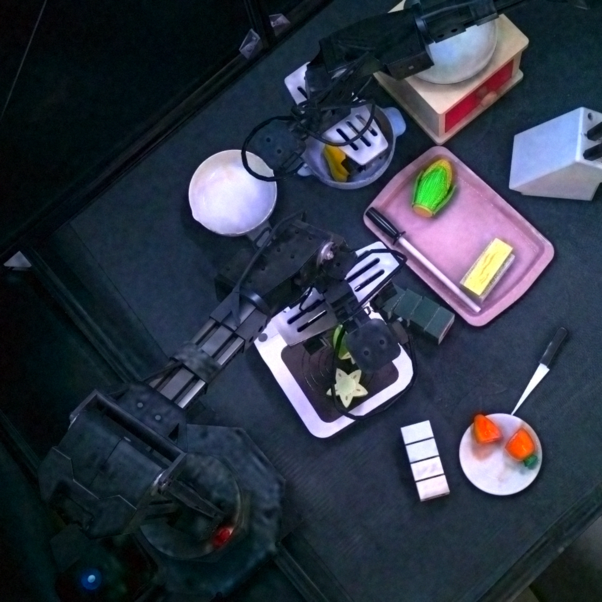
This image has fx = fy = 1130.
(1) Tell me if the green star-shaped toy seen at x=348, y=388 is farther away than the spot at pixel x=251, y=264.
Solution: Yes.
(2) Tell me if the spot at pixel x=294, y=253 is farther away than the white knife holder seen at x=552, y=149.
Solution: No.
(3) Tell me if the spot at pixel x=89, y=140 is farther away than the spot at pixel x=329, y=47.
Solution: Yes.
